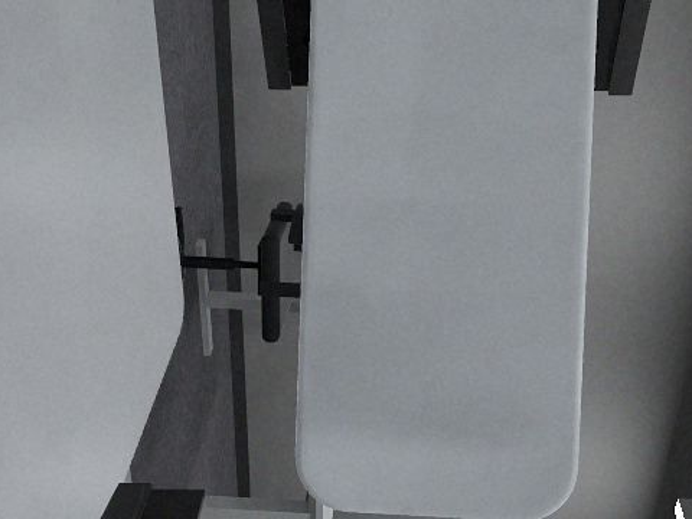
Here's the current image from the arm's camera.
What depth would a depth sensor at the camera report for pixel (116, 59)? (Unit: inches)
about 27.6 inches
Based on this photo, what's the distance between pixel (163, 263) and pixel (431, 330)? (Unit: inches)
about 28.8 inches
Depth of pixel (137, 420) from the viewer? (Unit: inches)
about 32.0 inches
If you measured straight from pixel (307, 22) to pixel (137, 420) with a ruler, what would you get? (Unit: inches)
about 26.8 inches
Given 13 inches, is pixel (90, 169) nearer the camera than that? Reply YES or NO.
NO
What's the camera's distance to pixel (26, 192)? (Unit: inches)
about 21.6 inches
